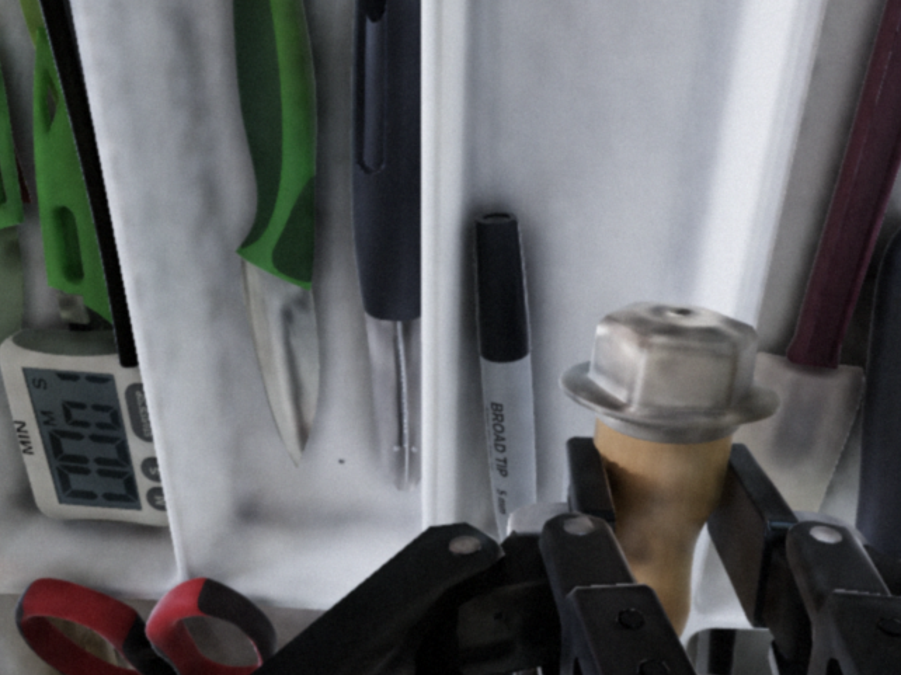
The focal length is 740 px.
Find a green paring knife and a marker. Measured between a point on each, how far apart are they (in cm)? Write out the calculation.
Green paring knife: pixel (281, 257), depth ~ 25.5 cm
Marker: pixel (514, 423), depth ~ 27.4 cm
Difference in the image plane ~ 10.0 cm
Depth difference = 27.4 - 25.5 = 1.9 cm
Distance = sqrt(difference in the image plane**2 + depth difference**2) = sqrt(10.0**2 + 1.9**2) = 10.2 cm
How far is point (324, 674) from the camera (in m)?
0.086
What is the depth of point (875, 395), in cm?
26.2
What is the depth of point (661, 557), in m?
0.154
